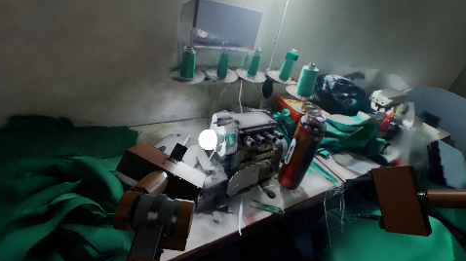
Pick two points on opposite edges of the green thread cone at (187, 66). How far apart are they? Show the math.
Actual size: about 11.9 cm
Opposite edges: (186, 78), (190, 46)
Size in the image = sqrt((190 - 186)^2 + (78 - 46)^2) = 32 px
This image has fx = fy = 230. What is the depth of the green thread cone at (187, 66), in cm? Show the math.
Distance = focal length * actual size / size in the image = 230 * 11.9 / 32 = 85.5 cm
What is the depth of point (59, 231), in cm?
46.4
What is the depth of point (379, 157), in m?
1.095
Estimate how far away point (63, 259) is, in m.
0.455
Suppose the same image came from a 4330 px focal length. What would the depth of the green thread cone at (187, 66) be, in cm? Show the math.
Distance = focal length * actual size / size in the image = 4330 * 11.9 / 32 = 1610.2 cm
